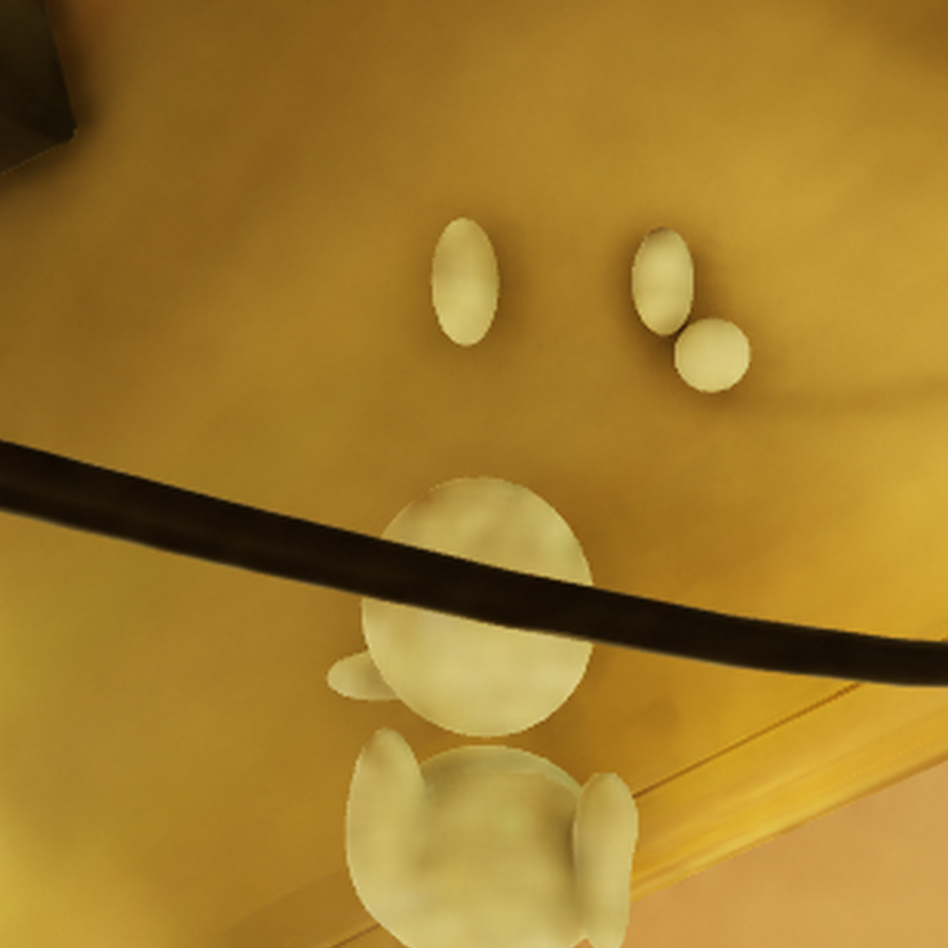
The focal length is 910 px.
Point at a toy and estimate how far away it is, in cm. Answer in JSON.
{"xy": [452, 897], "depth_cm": 14.5}
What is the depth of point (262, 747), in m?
0.251
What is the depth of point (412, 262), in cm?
22.1
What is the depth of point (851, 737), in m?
0.191
